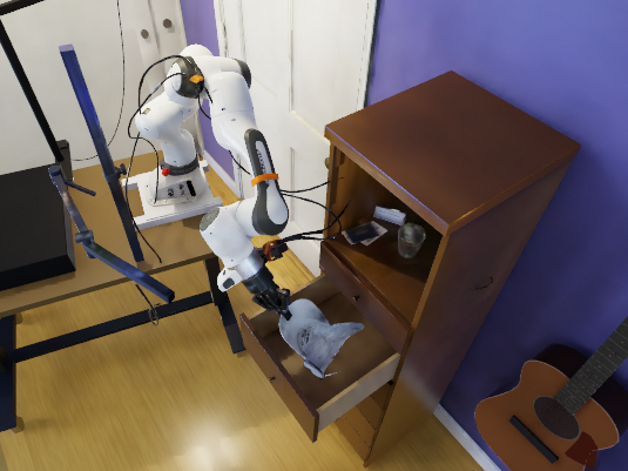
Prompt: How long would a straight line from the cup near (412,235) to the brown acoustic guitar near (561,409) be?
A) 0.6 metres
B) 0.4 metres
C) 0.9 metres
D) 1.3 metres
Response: A

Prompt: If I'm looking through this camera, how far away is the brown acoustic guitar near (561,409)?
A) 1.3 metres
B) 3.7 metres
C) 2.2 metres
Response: A

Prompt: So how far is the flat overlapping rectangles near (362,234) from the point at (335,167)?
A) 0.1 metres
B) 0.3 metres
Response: B

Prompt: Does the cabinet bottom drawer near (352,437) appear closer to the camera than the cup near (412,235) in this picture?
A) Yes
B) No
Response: B

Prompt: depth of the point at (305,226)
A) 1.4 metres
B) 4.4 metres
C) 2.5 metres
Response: C

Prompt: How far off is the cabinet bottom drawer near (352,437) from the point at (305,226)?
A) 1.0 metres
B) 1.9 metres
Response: A

